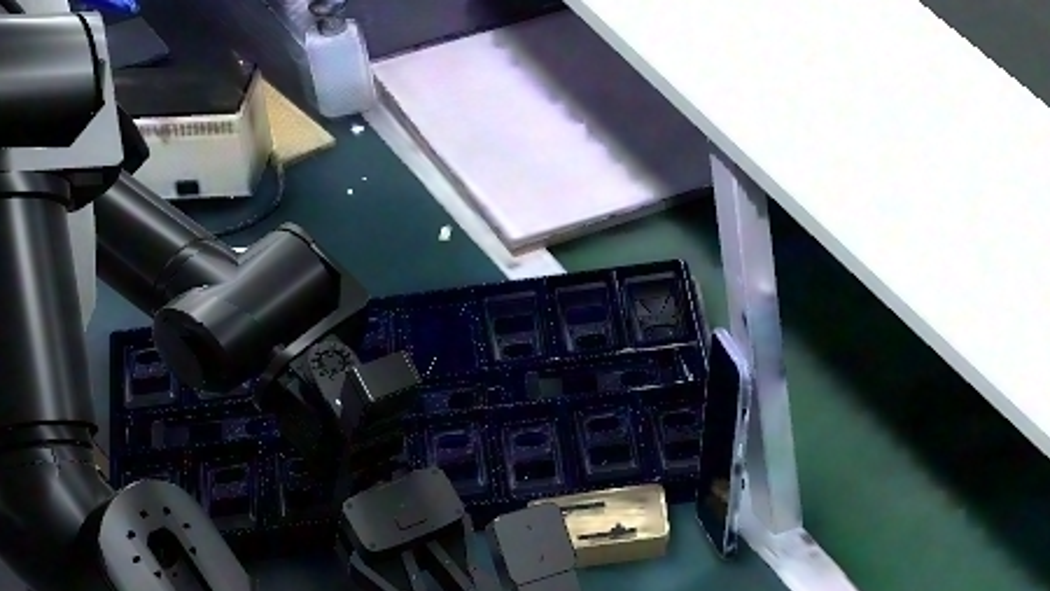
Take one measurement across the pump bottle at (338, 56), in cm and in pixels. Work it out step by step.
True size ~ 4.8 cm
Endpoints: (310, 62), (366, 51)
Size in pixels = sqrt((366 - 310)**2 + (62 - 51)**2) = 57 px
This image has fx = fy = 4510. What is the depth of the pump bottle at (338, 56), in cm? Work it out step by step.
Distance = focal length * true size / size in pixels = 4510 * 4.8 / 57 = 379.8 cm
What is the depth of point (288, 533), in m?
3.28
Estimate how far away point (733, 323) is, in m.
3.17
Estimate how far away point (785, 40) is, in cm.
311.9
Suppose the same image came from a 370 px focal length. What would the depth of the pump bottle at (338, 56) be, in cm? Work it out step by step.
Distance = focal length * true size / size in pixels = 370 * 4.8 / 57 = 31.2 cm
